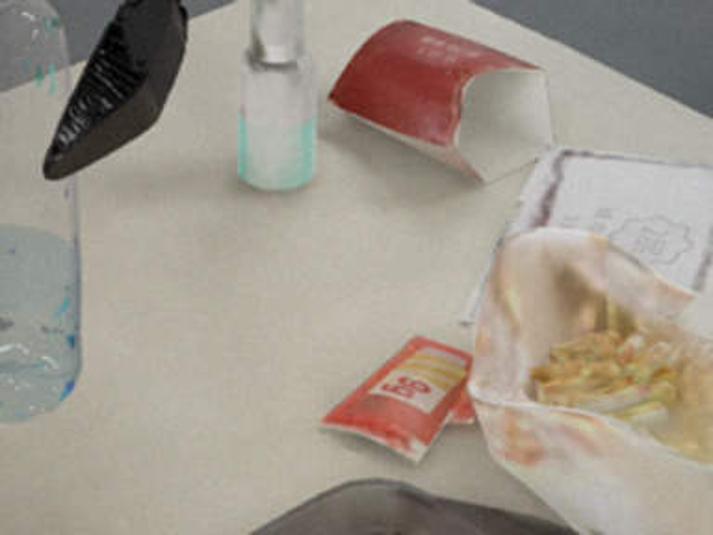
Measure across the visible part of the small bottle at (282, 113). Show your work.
Real span ≈ 3.8 cm
Edges: (237, 113), (315, 113)
Apparent span = 315 - 237 = 78 px
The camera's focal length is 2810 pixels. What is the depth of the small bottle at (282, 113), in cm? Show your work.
Depth = focal length * real span / apparent span = 2810 * 3.8 / 78 = 136.9 cm
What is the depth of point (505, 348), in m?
1.23
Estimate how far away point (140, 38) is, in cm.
113.0
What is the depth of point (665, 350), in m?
1.22
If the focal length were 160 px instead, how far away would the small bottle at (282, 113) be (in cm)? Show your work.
Depth = focal length * real span / apparent span = 160 * 3.8 / 78 = 7.8 cm
